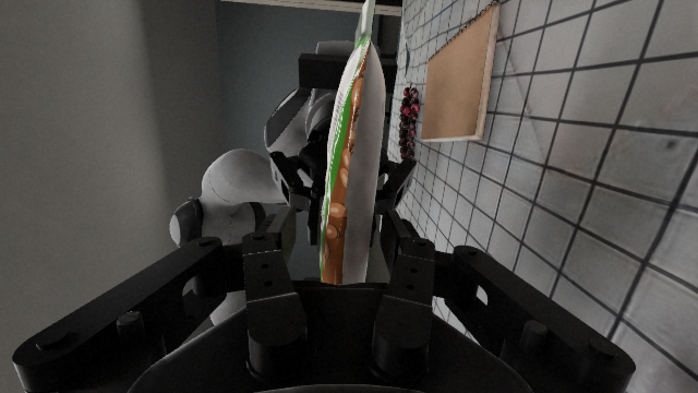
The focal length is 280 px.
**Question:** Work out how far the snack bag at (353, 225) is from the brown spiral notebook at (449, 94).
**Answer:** The distance is about 370 millimetres.

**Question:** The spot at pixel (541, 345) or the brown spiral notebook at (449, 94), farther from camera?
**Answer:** The farther one is the brown spiral notebook at (449, 94).

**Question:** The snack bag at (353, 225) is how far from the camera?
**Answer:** 119 millimetres.

